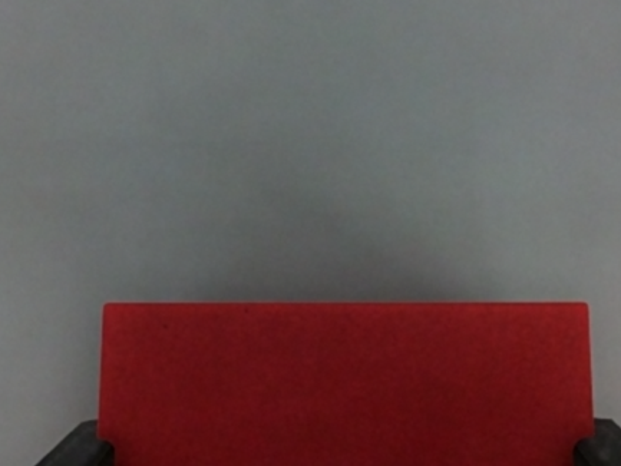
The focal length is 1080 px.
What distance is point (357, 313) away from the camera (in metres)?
0.11

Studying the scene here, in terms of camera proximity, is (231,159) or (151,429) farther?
(231,159)

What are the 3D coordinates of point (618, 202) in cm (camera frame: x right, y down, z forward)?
(4.8, -0.5, 16.5)

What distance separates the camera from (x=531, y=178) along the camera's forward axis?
0.544 ft

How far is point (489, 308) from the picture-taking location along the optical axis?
11.1 cm

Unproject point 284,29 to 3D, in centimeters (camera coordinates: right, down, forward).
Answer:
(-0.4, -3.2, 17.0)

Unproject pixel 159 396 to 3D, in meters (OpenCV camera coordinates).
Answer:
(-0.015, 0.016, 0.110)

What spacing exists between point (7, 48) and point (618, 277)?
10.0 cm

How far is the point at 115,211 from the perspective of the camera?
0.541 feet

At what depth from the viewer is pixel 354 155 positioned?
0.17 meters

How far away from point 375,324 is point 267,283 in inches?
2.12

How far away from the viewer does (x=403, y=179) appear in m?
0.17

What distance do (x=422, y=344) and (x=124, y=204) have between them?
69mm

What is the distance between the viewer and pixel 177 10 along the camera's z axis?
0.17 meters

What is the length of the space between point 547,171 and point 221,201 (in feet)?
0.17

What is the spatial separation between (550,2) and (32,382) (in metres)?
0.10

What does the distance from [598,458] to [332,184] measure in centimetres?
7.3

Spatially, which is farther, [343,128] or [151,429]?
[343,128]

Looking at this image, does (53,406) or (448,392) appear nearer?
(448,392)

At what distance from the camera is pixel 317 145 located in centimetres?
16.7

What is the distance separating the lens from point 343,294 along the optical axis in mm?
162
